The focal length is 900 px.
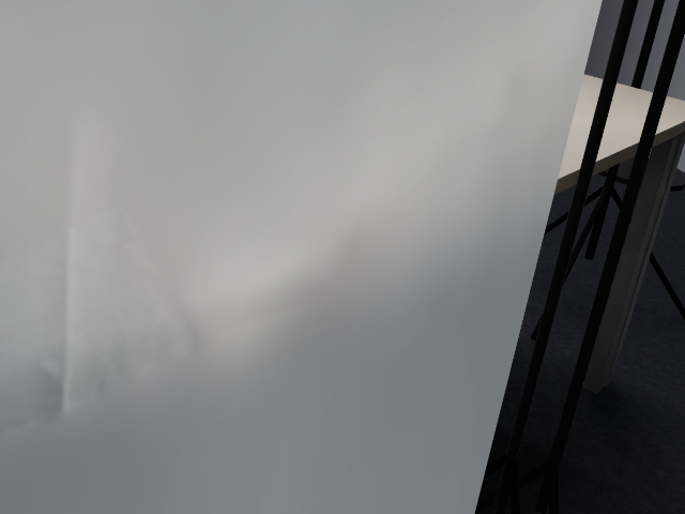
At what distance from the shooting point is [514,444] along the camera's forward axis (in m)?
1.411

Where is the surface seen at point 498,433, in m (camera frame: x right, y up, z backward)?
(0.350, -0.395, -2.010)

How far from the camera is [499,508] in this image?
1.409m

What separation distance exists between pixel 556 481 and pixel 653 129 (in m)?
0.585

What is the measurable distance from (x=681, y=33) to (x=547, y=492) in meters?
0.738

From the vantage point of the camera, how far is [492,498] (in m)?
1.512

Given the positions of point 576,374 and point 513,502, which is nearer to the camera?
point 576,374

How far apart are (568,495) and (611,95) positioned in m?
0.971

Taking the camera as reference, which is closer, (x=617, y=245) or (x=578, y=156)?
(x=617, y=245)

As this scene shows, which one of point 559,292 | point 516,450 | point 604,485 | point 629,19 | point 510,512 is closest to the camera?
point 629,19

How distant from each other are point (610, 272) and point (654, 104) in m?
0.247

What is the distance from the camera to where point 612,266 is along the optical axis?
1.279 m

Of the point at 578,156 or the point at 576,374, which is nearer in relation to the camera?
the point at 576,374

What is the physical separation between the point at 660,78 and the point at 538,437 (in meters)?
1.060

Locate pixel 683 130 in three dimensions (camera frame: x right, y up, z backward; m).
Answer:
(0.698, 0.260, -1.833)

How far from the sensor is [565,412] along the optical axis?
1.388 m

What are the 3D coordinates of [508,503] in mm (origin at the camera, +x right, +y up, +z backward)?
(333, -493, -1790)

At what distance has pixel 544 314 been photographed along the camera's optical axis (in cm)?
131.9

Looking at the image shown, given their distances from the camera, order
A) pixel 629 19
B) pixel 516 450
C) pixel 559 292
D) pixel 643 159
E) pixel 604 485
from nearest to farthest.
1. pixel 629 19
2. pixel 643 159
3. pixel 559 292
4. pixel 516 450
5. pixel 604 485

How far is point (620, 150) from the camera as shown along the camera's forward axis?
154.8cm

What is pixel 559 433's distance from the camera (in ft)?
4.607

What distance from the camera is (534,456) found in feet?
6.388

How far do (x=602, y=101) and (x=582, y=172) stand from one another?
3.98 inches
